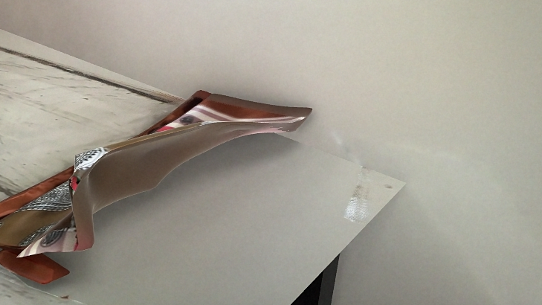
[request] What is the depth value of the spot at (138, 178)? Use a full sentence.
[reply] Relative to the camera, the spot at (138, 178) sits at a depth of 0.45 meters.
[request] Okay, how far behind the spot at (106, 186) does the spot at (201, 102) sit? Use a full sentence.
[reply] The offset in depth of the spot at (201, 102) relative to the spot at (106, 186) is 0.21 meters.
[request] Is the brown scarf at (22, 242) more than 0.2 meters from where the picture was taken?
[reply] Yes
[request] What distance separates the spot at (97, 198) from the camera? Use a full sentence.
[reply] The camera sees the spot at (97, 198) at a depth of 0.41 meters.
[request] So which is further, the spot at (51, 215) or the spot at (94, 161)? Use a full sentence.
[reply] Comparing how far the spot at (51, 215) and the spot at (94, 161) are from the camera, the farther is the spot at (51, 215).
[request] If I'm looking through this camera, how far away is the spot at (39, 256)? Use a full sentence.
[reply] The spot at (39, 256) lies at roughly 0.42 meters from the camera.
